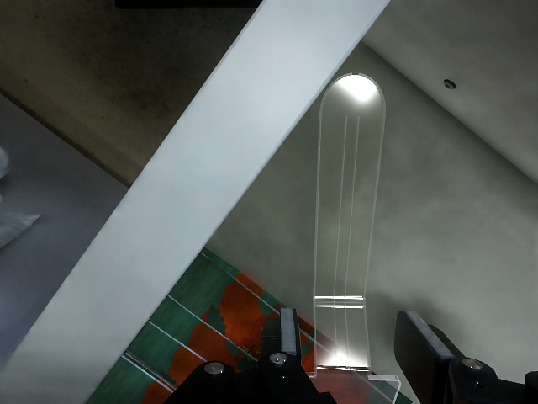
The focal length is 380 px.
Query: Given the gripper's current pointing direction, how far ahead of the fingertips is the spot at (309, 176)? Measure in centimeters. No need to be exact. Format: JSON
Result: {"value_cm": 2}
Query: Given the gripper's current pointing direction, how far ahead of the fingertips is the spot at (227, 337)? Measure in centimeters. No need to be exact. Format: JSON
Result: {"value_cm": 2}
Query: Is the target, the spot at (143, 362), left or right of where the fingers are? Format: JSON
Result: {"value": "left"}
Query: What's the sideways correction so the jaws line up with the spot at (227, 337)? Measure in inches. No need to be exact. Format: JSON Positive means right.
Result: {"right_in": -2}
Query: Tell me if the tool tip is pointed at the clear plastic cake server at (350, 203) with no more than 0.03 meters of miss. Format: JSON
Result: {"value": false}
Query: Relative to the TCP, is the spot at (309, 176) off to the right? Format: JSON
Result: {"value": false}
